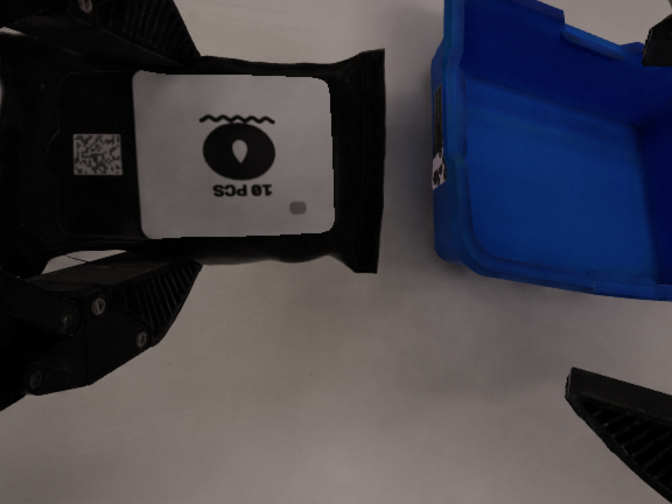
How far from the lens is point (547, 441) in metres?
0.38

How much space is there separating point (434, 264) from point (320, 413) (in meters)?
0.15

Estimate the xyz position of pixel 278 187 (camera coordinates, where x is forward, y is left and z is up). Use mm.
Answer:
(166, 20, 22)

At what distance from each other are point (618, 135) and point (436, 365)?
344 millimetres

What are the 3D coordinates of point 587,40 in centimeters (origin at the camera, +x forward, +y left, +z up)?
(41.5, -22.5, 18.9)

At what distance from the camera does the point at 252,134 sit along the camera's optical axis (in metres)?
0.16

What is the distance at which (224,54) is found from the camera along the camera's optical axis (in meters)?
0.36

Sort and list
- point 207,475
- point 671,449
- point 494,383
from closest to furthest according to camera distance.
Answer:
point 671,449
point 207,475
point 494,383

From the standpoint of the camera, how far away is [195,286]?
31.6 centimetres

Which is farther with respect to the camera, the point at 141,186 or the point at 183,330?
the point at 183,330

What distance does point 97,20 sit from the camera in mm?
121

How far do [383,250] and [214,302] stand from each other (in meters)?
0.13

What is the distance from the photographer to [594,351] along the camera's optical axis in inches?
16.58

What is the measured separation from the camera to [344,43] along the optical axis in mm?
406

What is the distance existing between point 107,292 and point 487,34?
0.39 meters

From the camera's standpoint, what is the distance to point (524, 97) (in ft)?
1.53

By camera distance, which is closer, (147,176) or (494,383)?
(147,176)
